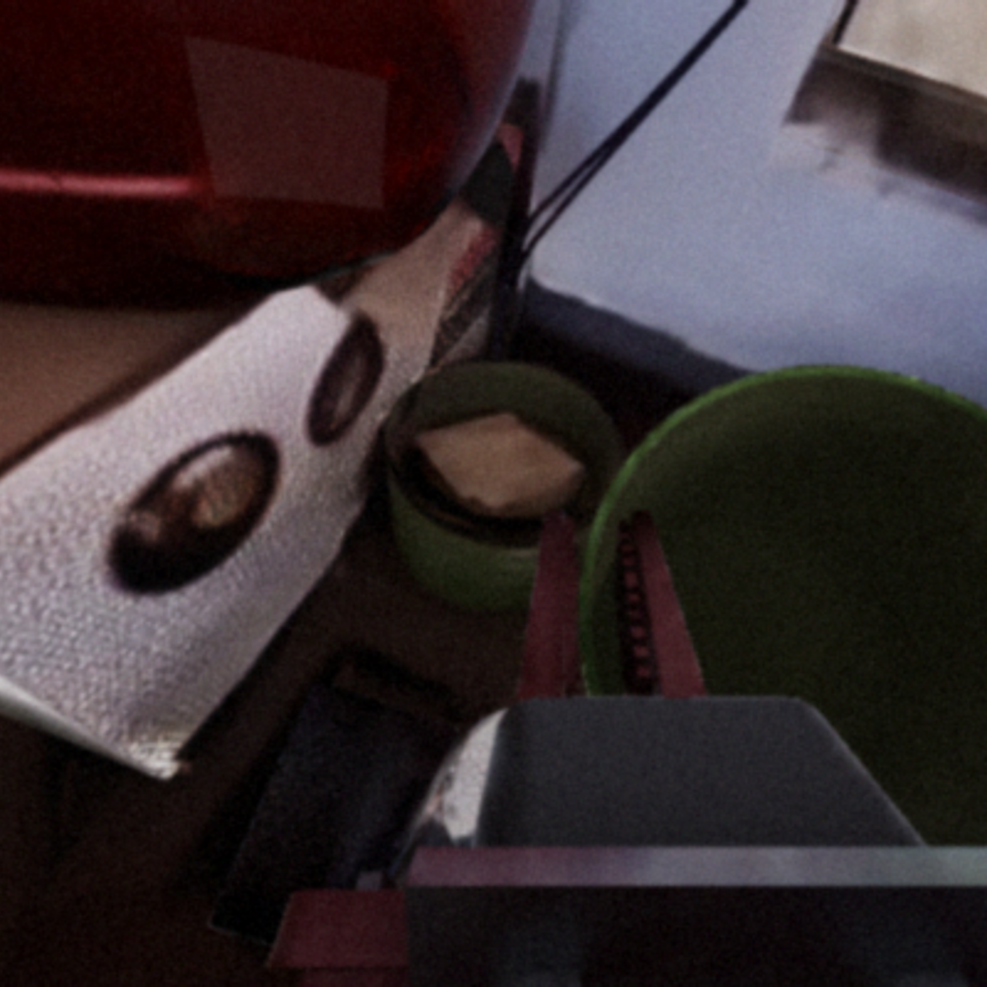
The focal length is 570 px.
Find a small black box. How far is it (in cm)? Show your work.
Location: (386, 768)
Edges: (264, 796), (402, 858)
Apparent size = √((402 − 264)² + (858 − 796)²) = 151 px
Real size ≈ 5.3 cm
Distance from the camera = focal length × real size ÷ apparent size = 570 × 5.3 ÷ 151 = 20.0 cm
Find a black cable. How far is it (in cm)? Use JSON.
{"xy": [642, 114], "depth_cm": 24.0}
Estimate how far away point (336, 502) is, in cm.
25.5
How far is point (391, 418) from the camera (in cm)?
26.1
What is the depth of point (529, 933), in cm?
2.4
